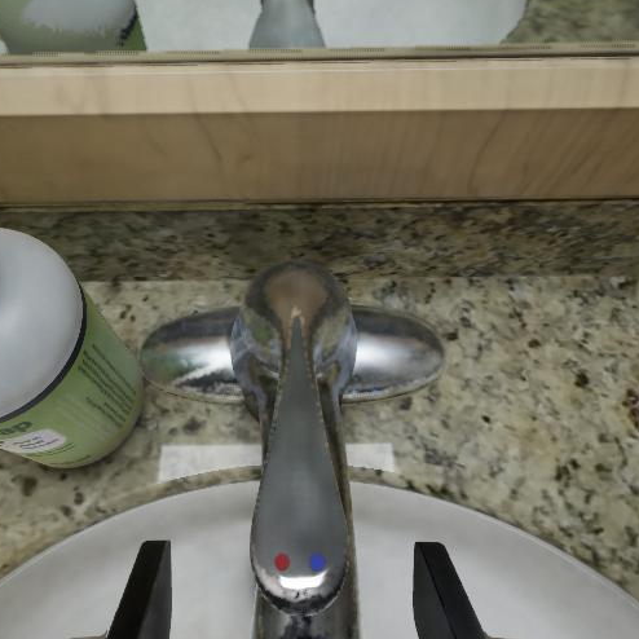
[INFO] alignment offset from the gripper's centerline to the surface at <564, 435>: Right: 140 mm, then down: 23 mm
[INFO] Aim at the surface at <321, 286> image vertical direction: Up
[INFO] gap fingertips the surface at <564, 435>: 190 mm
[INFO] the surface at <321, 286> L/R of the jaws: Right
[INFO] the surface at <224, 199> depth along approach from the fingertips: 110 mm
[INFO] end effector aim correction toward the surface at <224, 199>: Left: 26 mm, then up: 93 mm
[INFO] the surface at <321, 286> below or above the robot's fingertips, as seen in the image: Above
